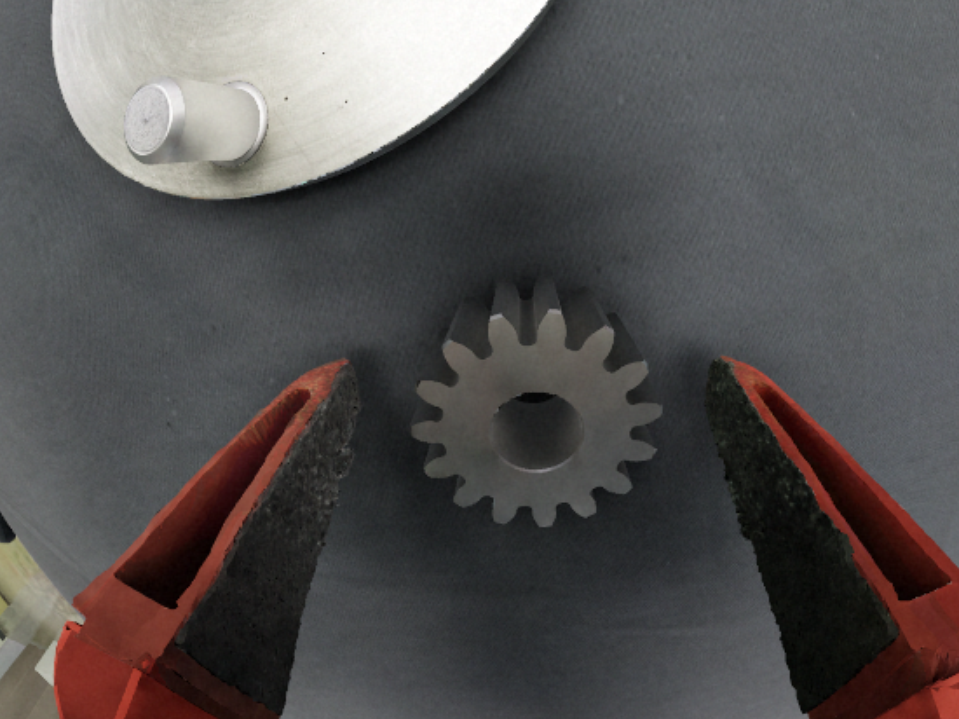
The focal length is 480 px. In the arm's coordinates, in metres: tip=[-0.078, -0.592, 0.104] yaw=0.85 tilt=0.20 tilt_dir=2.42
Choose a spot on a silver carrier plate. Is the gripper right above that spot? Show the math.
Silver carrier plate: pixel (394, 16)
Spot straight below the gripper: (529, 370)
Gap right in the picture ≈ -0.024 m
Gap up in the picture ≈ 0.072 m
Picture right, in the arm's axes = (cos(yaw), sin(yaw)) = (cos(0.85), sin(0.85)) = (0.660, 0.751)
Picture up, in the arm's axes = (-sin(yaw), cos(yaw)) = (-0.751, 0.660)
Move = gap right × picture right + gap up × picture up = -0.024 × (0.660, 0.751) + 0.072 × (-0.751, 0.660) = (-0.070, 0.029) m
Goal = tip + move = (-0.078, -0.592) + (-0.070, 0.029) = (-0.148, -0.563) m
Distance to move = √((-0.070)² + 0.029²) = 0.076 m
Lined up (within 0.02 m)? 0.076 ≥ 0.02, so no
